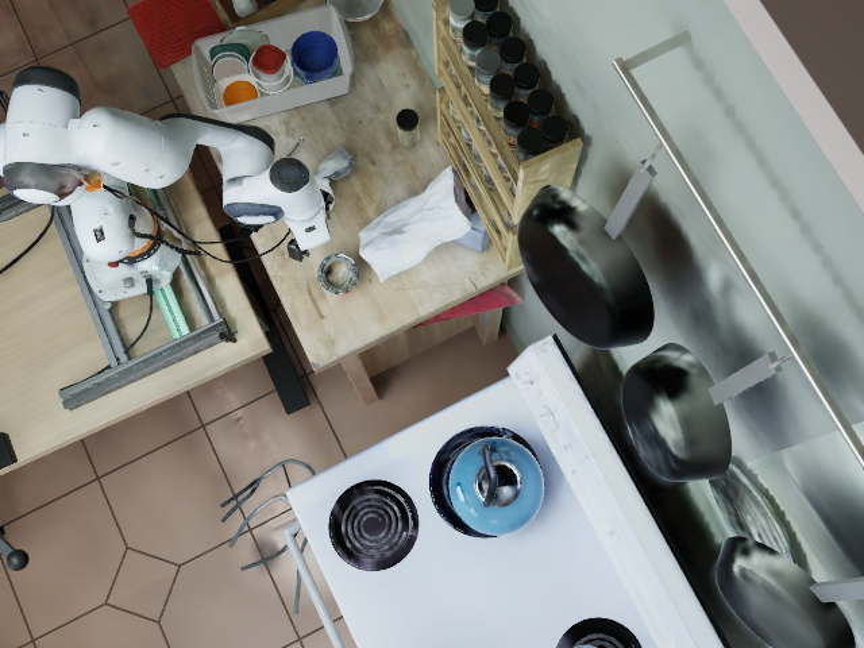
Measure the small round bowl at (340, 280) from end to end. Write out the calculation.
Physical span ≈ 8.9 cm
Endpoints: (317, 274), (358, 274)
Span in pixels = 358 − 317 = 41 px
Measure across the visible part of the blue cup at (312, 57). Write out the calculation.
Physical span ≈ 10.9 cm
Endpoints: (295, 66), (337, 45)
Span in pixels = √((337 − 295)² + (66 − 45)²) = 47 px
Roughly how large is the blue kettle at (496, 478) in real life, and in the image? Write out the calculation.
Physical span ≈ 19.6 cm
Endpoints: (496, 437), (496, 535)
Span in pixels = 535 − 437 = 98 px
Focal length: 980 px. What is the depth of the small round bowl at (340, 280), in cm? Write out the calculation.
Distance = focal length × physical span / span in pixels = 980 × 8.9 / 41 = 212.7 cm
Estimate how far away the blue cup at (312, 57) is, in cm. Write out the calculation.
Distance = focal length × physical span / span in pixels = 980 × 10.9 / 47 = 227.3 cm
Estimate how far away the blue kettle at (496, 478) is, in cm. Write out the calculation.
Distance = focal length × physical span / span in pixels = 980 × 19.6 / 98 = 196.0 cm
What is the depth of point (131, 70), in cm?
331.2
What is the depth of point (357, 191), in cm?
223.0
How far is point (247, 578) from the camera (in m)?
2.908
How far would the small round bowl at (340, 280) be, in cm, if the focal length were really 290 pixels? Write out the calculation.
Distance = focal length × physical span / span in pixels = 290 × 8.9 / 41 = 63.0 cm
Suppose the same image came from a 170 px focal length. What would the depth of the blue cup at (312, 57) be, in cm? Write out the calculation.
Distance = focal length × physical span / span in pixels = 170 × 10.9 / 47 = 39.4 cm
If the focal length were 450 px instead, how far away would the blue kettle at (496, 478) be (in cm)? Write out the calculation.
Distance = focal length × physical span / span in pixels = 450 × 19.6 / 98 = 90.0 cm
